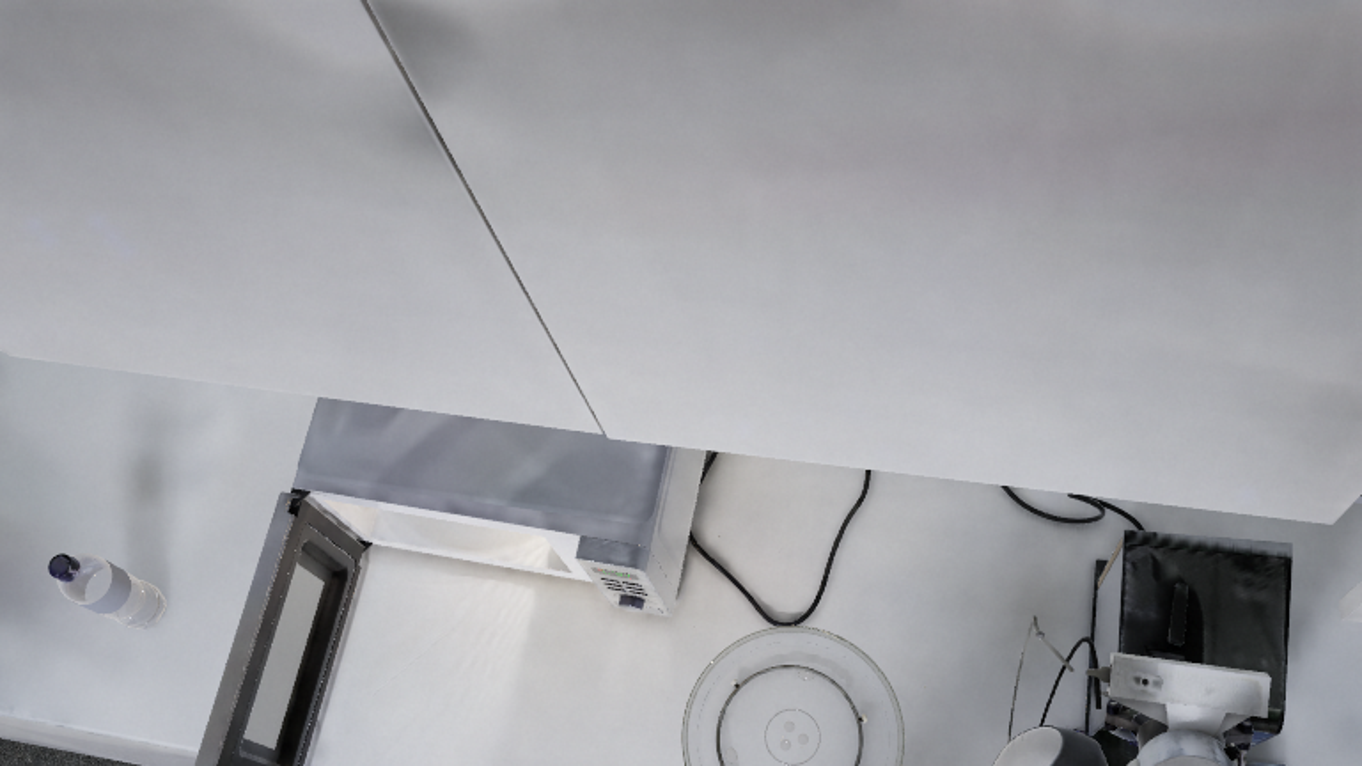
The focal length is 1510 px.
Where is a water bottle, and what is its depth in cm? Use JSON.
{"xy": [100, 580], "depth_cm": 184.9}
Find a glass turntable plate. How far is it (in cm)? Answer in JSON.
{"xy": [850, 658], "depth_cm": 185.2}
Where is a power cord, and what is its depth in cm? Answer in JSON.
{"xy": [1077, 497], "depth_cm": 179.7}
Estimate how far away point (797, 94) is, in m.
0.746
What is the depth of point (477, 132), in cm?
83.9
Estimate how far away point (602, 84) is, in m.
0.768
